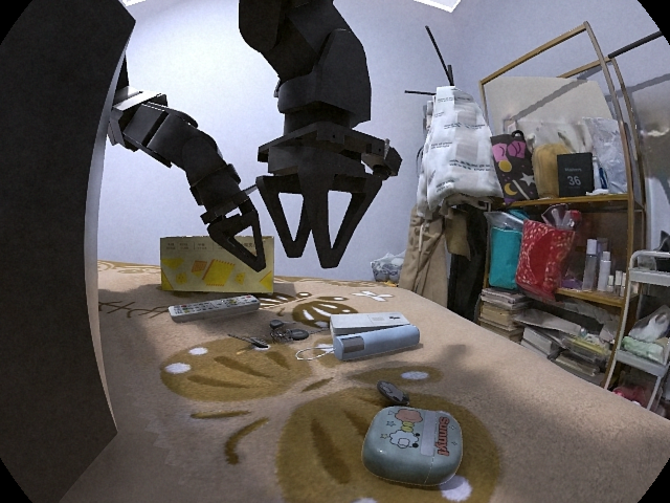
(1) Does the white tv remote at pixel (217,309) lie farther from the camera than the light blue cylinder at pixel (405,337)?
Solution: Yes.
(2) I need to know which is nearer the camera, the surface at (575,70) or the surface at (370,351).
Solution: The surface at (370,351).
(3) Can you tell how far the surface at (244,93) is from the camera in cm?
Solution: 149.6 centimetres.
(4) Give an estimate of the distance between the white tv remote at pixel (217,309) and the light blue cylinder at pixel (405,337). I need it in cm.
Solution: 27.2 centimetres.
